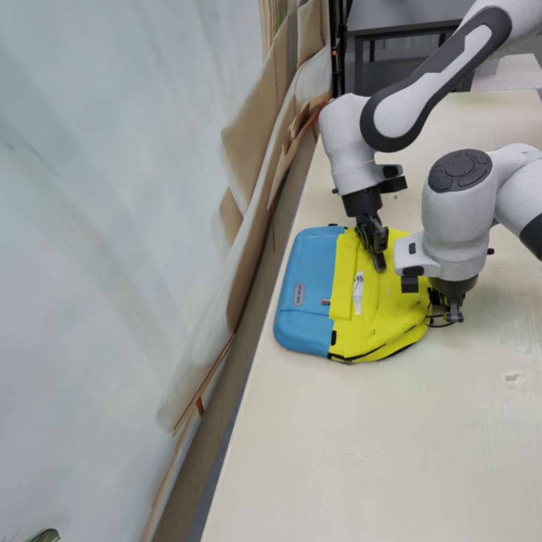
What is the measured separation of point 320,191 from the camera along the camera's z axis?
1.070 m

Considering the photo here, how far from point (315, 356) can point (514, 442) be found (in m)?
0.351

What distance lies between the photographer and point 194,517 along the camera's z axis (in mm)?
1248

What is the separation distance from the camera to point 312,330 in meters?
0.721

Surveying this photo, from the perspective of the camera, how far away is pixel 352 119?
0.675 metres

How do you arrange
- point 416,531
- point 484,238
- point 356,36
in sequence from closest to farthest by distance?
point 484,238 → point 416,531 → point 356,36

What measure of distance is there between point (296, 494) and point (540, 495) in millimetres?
357

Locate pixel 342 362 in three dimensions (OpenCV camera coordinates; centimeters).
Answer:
(14.1, 17.9, 72.0)

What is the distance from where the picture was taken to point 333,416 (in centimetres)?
65.8

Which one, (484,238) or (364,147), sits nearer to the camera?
(484,238)

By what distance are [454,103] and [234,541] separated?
1383 mm

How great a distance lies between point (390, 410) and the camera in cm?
64.8

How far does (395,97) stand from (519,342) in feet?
1.644

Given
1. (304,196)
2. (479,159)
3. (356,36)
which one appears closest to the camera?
(479,159)

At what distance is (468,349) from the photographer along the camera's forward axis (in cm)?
69.3

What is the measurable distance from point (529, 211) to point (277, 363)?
1.638ft

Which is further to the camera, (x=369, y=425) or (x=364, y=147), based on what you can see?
(x=364, y=147)

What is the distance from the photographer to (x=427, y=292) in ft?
2.419

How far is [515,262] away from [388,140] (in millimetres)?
447

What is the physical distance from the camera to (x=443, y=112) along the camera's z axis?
122.6 cm

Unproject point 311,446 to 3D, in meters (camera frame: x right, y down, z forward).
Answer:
(0.071, 0.300, 0.633)

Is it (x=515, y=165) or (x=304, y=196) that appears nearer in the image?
(x=515, y=165)

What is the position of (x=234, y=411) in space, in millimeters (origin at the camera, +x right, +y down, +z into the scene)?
(-142, 554, 1457)
